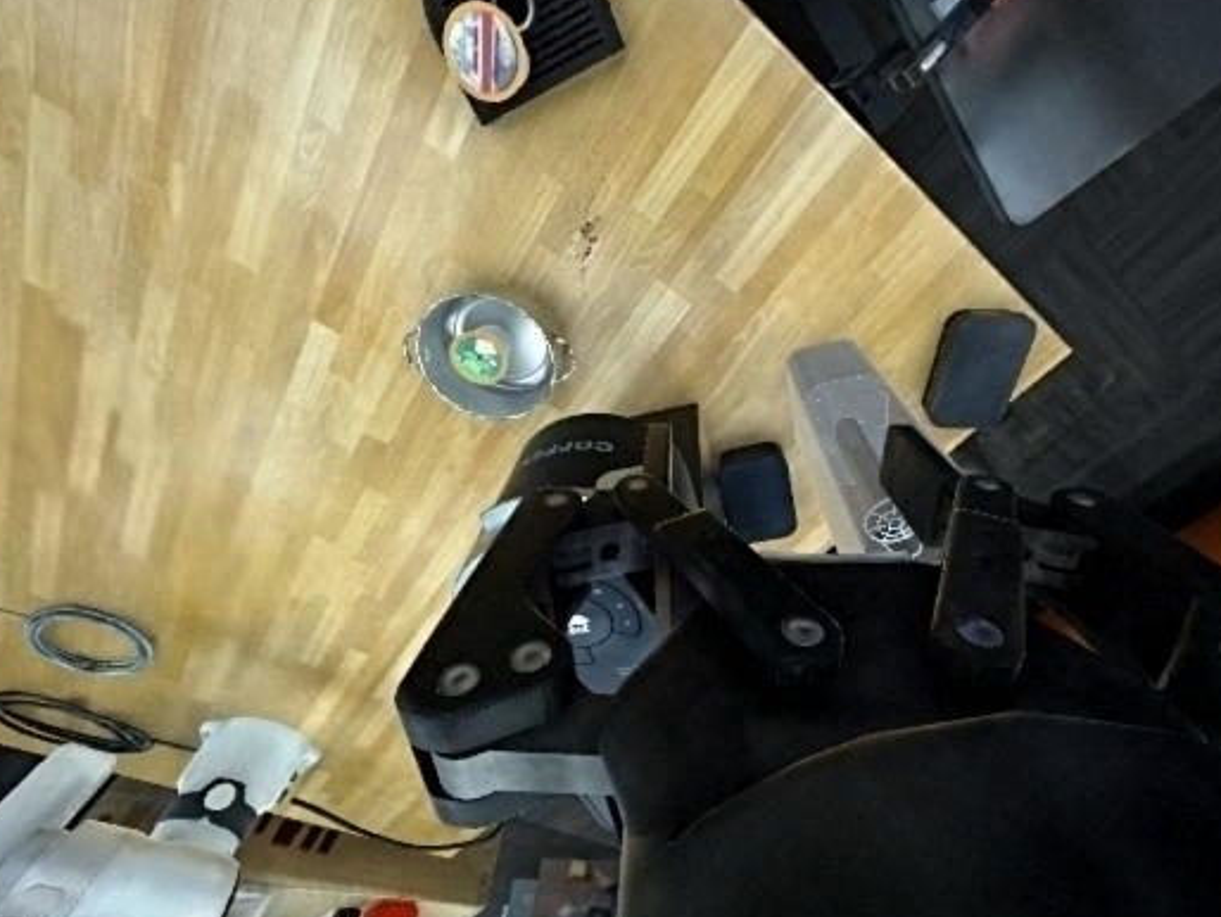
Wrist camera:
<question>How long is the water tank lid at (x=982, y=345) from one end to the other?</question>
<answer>Around 124 mm</answer>
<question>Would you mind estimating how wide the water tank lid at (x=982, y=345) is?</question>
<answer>Around 81 mm</answer>
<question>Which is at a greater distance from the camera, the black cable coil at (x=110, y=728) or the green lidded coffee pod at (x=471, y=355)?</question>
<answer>The black cable coil</answer>
